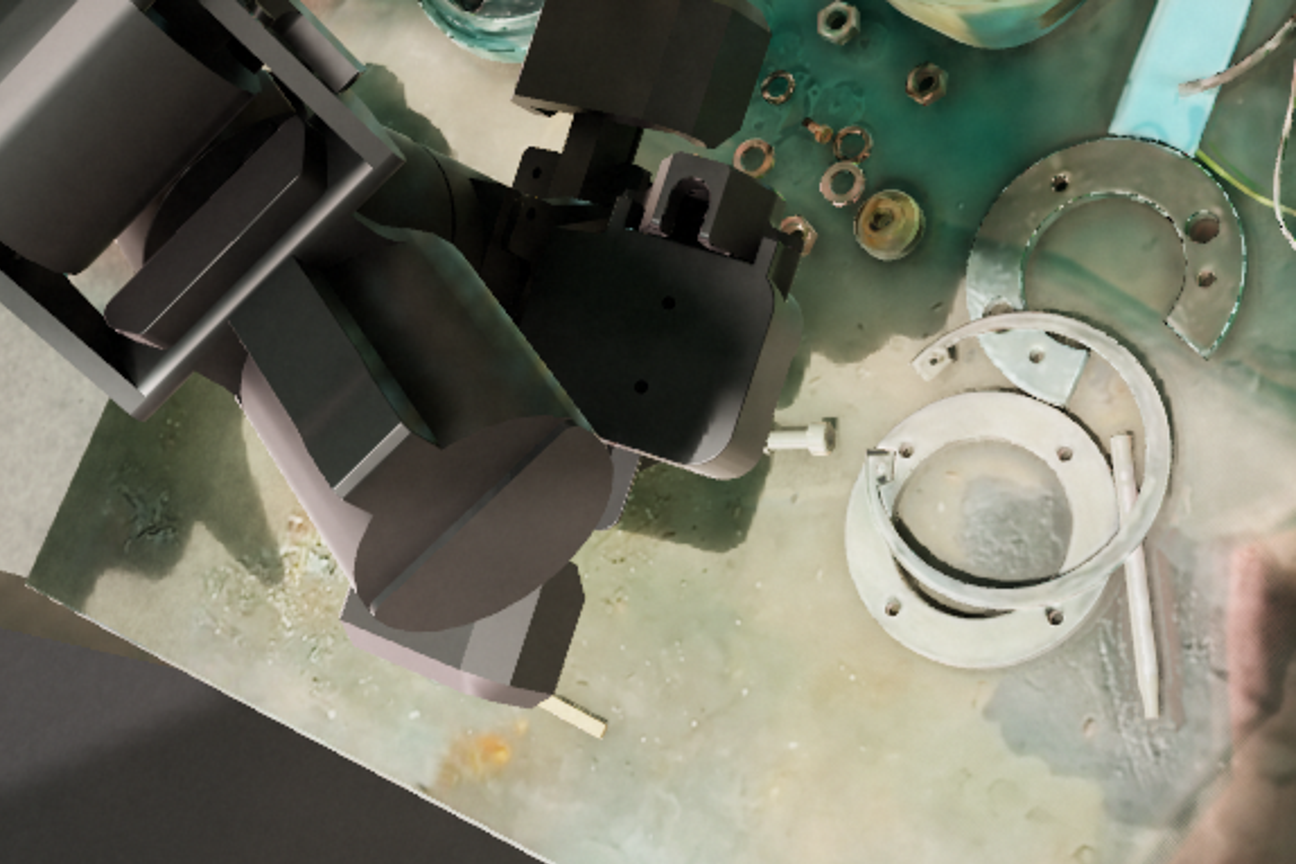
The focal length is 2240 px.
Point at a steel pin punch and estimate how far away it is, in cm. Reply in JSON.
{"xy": [1139, 587], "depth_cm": 62.7}
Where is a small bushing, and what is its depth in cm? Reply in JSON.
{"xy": [906, 210], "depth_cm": 68.0}
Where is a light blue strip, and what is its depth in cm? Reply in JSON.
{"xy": [1163, 48], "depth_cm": 66.3}
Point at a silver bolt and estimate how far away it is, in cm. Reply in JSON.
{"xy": [820, 436], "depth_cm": 67.4}
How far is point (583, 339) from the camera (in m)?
0.514
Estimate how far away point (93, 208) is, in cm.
43.2
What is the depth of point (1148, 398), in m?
0.635
